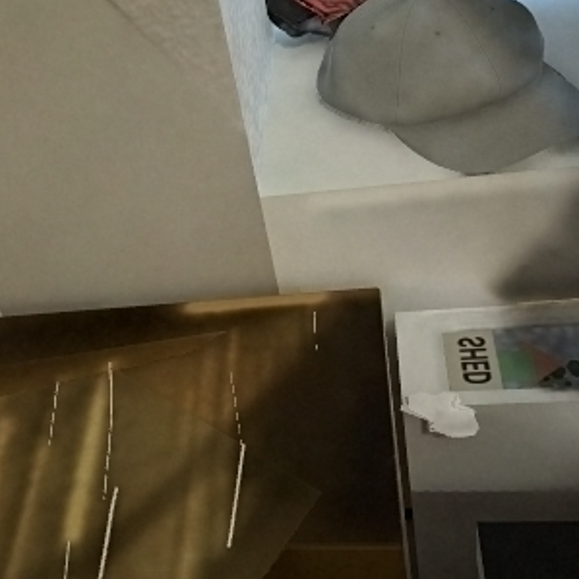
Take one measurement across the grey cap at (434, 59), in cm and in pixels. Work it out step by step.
Real span ≈ 22.7 cm
Endpoints: (350, 12), (573, 137)
Span in the image = √((573 − 350)² + (137 − 12)²) = 256 px
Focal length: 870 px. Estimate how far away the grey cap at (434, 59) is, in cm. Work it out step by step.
Distance = focal length × real span / span in the image = 870 × 22.7 / 256 = 77.1 cm
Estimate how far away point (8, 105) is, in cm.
75.3
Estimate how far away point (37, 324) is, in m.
0.880
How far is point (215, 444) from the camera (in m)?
0.714
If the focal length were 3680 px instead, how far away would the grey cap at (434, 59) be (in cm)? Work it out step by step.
Distance = focal length × real span / span in the image = 3680 × 22.7 / 256 = 326.3 cm
